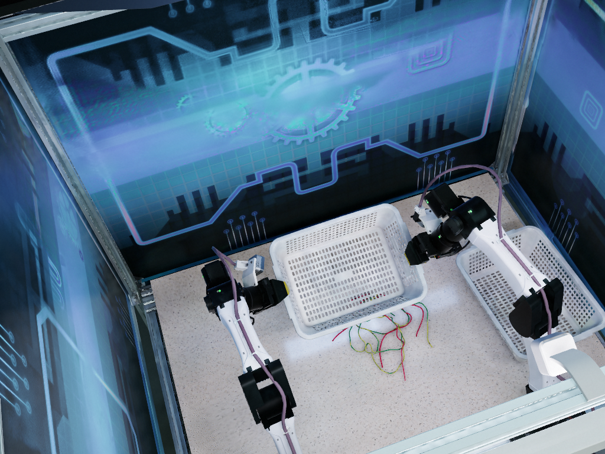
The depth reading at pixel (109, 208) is 5.9 ft.
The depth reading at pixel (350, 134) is 6.1 ft.
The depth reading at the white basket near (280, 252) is 5.8 ft.
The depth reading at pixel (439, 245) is 5.2 ft.
